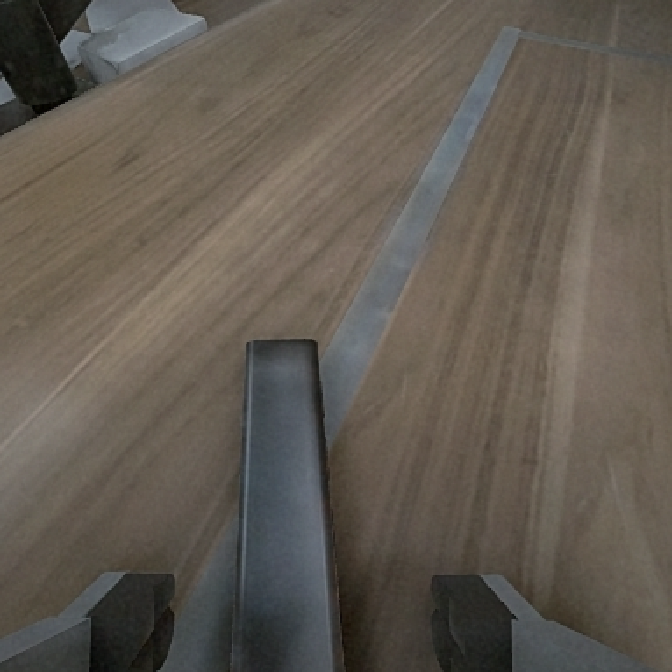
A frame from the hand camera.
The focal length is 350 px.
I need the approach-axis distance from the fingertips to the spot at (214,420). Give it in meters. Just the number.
0.044
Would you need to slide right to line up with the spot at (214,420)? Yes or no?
no
